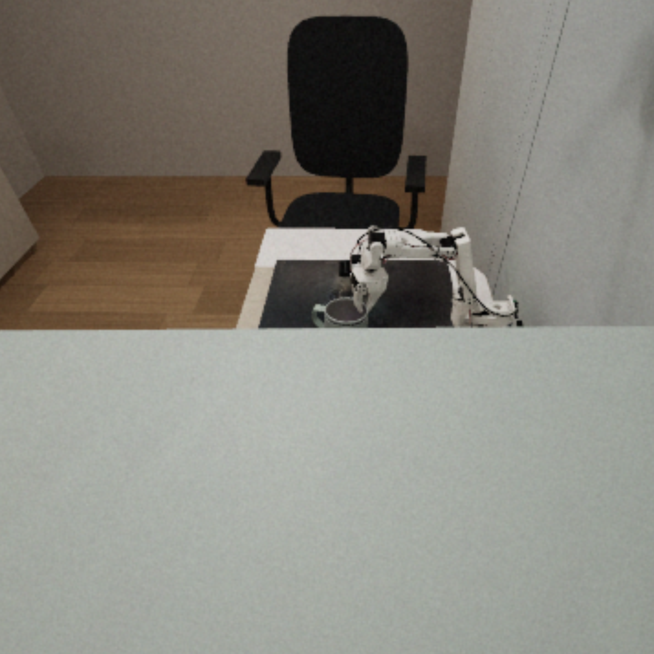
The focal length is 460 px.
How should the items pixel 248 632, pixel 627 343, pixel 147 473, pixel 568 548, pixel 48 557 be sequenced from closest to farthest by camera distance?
pixel 248 632
pixel 568 548
pixel 48 557
pixel 147 473
pixel 627 343

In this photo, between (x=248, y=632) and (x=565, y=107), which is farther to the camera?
(x=565, y=107)

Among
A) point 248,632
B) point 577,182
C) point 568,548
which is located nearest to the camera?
point 248,632

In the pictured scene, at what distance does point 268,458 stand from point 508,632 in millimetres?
241

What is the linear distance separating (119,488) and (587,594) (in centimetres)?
40.1

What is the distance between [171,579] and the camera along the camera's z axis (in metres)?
0.362

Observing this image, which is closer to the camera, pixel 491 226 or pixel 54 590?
pixel 54 590

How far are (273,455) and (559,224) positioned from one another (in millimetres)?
789

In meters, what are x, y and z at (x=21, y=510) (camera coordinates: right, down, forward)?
(-0.272, 0.165, 0.417)

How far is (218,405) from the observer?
49.1 centimetres

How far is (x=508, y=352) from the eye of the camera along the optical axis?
0.520m

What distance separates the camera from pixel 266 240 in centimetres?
133.2

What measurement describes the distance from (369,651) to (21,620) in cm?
26.3

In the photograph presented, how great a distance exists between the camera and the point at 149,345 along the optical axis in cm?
56.8

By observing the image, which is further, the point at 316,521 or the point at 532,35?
the point at 532,35

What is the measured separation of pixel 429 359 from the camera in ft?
1.705

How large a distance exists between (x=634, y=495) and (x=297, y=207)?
70.50 inches

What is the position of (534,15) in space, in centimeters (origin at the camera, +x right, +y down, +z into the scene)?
(49.9, -74.2, 113.3)

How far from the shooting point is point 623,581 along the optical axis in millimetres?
335

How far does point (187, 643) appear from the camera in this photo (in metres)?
0.327

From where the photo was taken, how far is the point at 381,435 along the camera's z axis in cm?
44.9

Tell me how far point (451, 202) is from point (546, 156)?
1.214 meters

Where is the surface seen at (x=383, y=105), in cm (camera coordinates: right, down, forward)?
(22.5, -85.3, 183.6)
